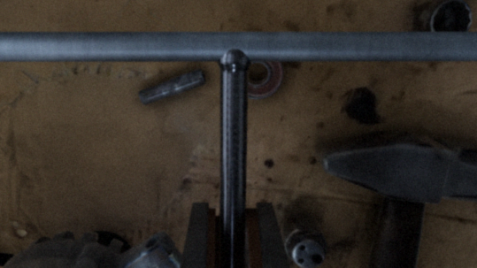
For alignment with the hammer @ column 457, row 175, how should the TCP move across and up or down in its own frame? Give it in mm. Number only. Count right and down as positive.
(165, 94)

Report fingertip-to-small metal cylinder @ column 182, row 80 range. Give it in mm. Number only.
192

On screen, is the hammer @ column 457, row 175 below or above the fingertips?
above

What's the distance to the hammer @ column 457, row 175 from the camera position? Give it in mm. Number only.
274

